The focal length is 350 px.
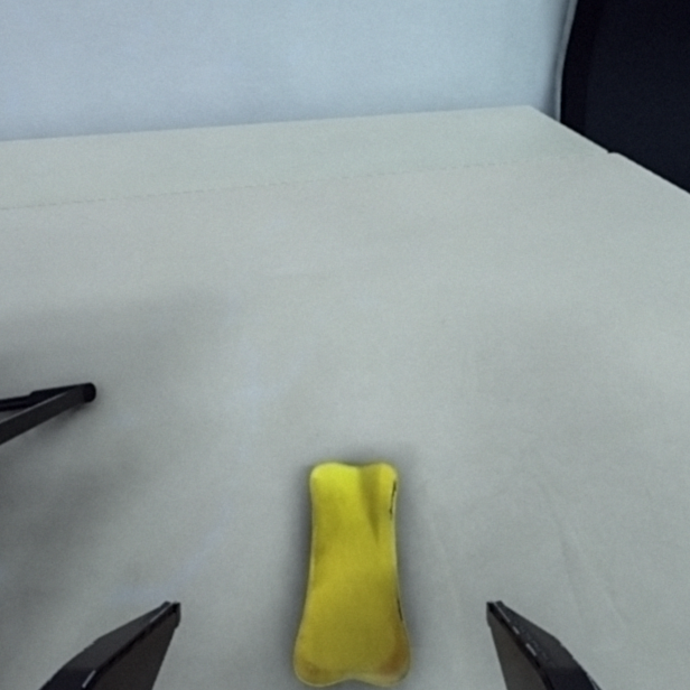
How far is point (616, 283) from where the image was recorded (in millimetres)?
245

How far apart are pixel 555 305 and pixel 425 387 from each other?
11.9cm

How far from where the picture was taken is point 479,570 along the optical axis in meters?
0.148

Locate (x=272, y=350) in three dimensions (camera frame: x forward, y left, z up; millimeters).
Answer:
(223, 43, 1)

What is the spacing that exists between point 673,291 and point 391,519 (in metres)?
0.264

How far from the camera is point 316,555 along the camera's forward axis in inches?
5.31

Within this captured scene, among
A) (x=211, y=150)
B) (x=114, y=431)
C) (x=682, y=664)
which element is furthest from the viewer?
(x=211, y=150)

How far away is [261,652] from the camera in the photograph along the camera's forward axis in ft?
0.455

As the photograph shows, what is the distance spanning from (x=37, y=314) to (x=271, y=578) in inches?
9.46

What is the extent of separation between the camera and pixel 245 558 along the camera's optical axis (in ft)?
0.513

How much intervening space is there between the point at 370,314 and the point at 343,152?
0.281 meters

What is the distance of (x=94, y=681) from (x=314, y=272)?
0.231 m

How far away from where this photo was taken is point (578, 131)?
501mm

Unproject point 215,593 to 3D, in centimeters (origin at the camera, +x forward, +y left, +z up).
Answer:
(15.0, 4.8, -9.3)

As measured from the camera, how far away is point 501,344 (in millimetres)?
217

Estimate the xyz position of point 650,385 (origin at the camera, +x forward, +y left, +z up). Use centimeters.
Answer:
(19.3, -17.6, -2.0)

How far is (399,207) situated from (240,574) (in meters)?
0.301

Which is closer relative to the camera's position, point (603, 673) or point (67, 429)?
point (603, 673)

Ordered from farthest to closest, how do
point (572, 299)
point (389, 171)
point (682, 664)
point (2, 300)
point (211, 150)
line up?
1. point (211, 150)
2. point (389, 171)
3. point (2, 300)
4. point (572, 299)
5. point (682, 664)

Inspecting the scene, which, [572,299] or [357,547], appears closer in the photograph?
[357,547]

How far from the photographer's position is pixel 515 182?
1.143 feet

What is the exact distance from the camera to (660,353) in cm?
20.6

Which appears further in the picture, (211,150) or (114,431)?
(211,150)
